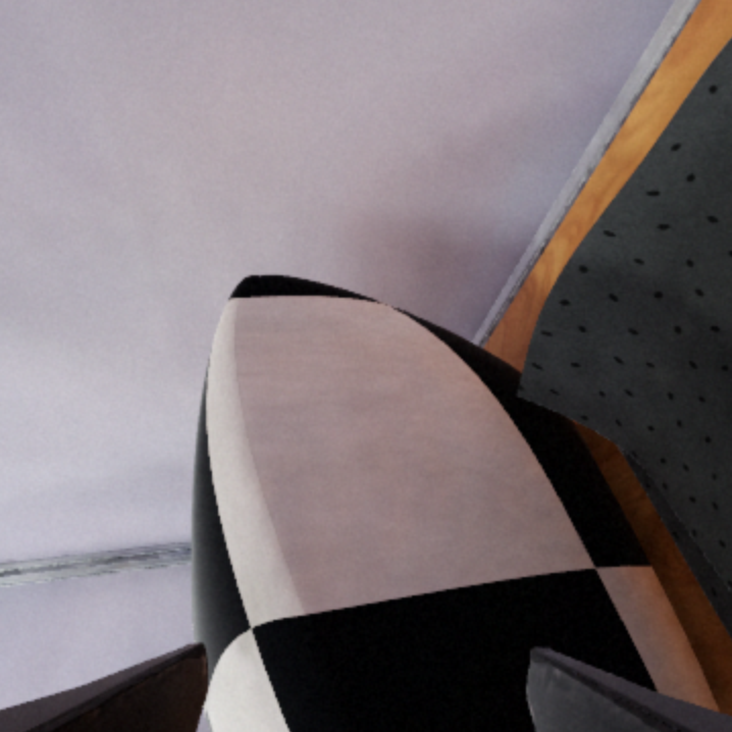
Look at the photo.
> does the spot at (331, 677) exceed 3 inches in distance from the camera
Yes
> Who is nearer to the camera, the spot at (184, 70) or the spot at (72, 439)?
spot at (184, 70)
> How far does the spot at (102, 624) lie from the point of view of this shot? Answer in inches. No need to be exact.
35
> From this vantage point, how far off is the spot at (306, 162)? Answer in inches. No need to be exact.
11
> Relative to the camera, is the spot at (84, 598) farther off than the spot at (567, 47)?
Yes
